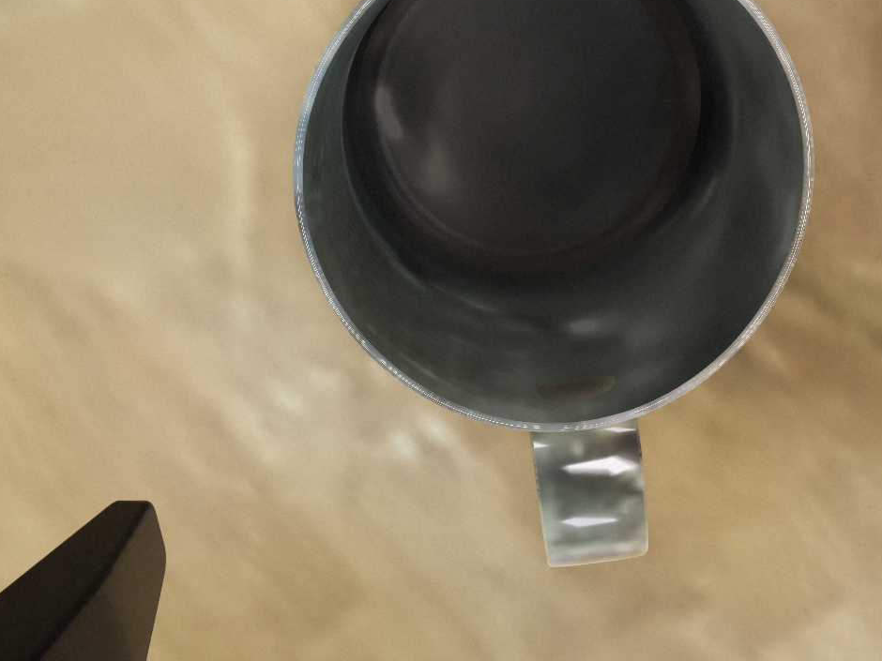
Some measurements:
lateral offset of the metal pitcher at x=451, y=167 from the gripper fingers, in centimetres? Left 1.2 cm
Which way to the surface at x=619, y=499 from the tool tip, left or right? Right
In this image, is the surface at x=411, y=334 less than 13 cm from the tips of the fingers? Yes
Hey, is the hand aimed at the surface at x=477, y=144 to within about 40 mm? Yes
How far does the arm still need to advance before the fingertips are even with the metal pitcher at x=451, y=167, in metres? 0.116 m
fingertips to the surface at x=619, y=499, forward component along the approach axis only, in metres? 0.027 m
